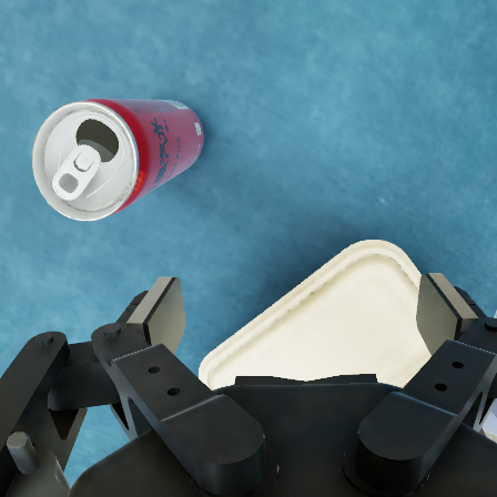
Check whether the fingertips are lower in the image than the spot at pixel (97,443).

no

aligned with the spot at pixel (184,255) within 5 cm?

no

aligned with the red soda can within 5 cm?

no

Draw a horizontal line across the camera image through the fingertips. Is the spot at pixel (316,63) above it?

yes

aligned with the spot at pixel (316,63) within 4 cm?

no

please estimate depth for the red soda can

17.1 cm

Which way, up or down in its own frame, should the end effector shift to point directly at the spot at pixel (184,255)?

down

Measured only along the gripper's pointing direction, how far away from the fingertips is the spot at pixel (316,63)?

17.9 cm

